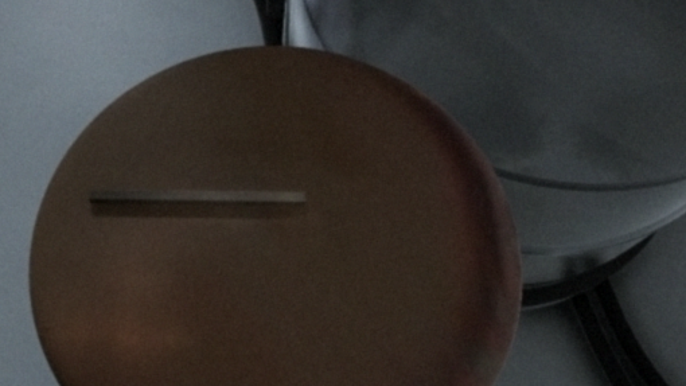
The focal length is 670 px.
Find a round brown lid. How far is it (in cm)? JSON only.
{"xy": [370, 261], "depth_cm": 12.8}
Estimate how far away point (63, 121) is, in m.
0.29
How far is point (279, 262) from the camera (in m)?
0.13
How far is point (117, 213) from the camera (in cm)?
13.1
